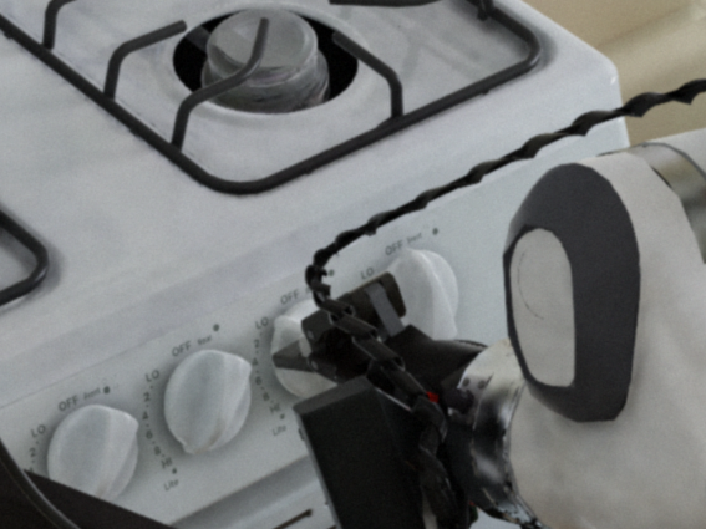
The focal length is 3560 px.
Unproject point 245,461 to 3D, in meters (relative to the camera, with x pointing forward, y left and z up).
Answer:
(1.829, 0.055, -0.101)

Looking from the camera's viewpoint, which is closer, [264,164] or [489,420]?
[489,420]

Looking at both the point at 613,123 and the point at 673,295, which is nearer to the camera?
the point at 673,295

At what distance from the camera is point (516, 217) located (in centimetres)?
154.4

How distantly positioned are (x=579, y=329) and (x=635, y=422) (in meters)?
0.048

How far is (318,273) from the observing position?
1.631 m

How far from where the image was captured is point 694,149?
1539 mm

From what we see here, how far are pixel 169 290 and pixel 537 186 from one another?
30.5cm

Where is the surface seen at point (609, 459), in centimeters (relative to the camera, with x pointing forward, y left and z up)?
(152.6, -11.0, -8.4)

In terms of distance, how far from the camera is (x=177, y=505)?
1.806 metres

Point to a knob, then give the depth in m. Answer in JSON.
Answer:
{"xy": [202, 423], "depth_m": 1.785}

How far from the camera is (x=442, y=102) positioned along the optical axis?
1910 millimetres

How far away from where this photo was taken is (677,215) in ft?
4.950

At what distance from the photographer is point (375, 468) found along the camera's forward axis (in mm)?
1599

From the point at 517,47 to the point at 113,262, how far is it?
30.7cm

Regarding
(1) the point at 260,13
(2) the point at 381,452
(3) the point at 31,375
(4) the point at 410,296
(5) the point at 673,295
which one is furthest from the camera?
(1) the point at 260,13

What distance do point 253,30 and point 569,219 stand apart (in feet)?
1.659

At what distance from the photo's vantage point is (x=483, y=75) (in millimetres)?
1978
